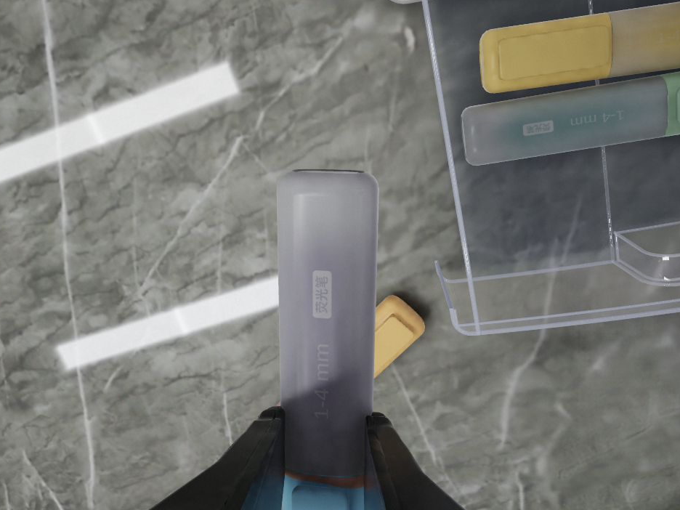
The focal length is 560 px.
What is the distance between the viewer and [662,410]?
0.271m

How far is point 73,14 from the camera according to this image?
0.778 ft

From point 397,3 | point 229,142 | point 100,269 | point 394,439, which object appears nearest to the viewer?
point 394,439

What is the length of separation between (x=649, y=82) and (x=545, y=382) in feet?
0.467

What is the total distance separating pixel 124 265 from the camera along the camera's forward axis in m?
0.269

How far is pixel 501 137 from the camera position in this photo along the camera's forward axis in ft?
0.699

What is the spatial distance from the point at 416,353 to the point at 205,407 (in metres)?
0.113

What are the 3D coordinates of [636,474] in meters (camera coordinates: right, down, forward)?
(0.150, 0.111, 0.282)

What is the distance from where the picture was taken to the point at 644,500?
28.6 centimetres

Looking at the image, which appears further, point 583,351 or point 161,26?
point 583,351

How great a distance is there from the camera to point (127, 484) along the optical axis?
306 millimetres

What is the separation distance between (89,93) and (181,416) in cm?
16.5

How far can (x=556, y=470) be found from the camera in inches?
11.21

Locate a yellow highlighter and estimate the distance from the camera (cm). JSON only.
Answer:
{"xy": [641, 46], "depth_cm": 20.0}

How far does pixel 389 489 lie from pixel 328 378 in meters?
0.040

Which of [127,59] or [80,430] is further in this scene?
[80,430]

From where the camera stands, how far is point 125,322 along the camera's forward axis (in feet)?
0.911

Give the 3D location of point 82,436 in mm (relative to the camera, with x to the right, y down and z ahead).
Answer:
(-139, 98, 299)
